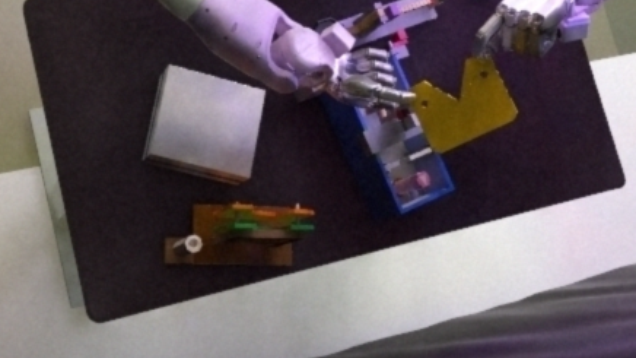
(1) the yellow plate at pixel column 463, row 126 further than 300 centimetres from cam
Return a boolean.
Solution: false
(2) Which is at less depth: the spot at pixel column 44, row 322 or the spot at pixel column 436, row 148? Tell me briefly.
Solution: The closer one is the spot at pixel column 436, row 148.
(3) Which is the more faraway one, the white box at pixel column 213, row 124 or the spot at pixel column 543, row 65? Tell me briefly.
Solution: It's the spot at pixel column 543, row 65.
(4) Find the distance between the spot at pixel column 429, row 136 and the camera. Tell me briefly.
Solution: The depth is 148 centimetres.
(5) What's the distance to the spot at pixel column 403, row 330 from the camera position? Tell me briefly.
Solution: 256 centimetres or so.
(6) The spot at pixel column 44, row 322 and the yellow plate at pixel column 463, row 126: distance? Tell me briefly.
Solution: That's roughly 125 centimetres.
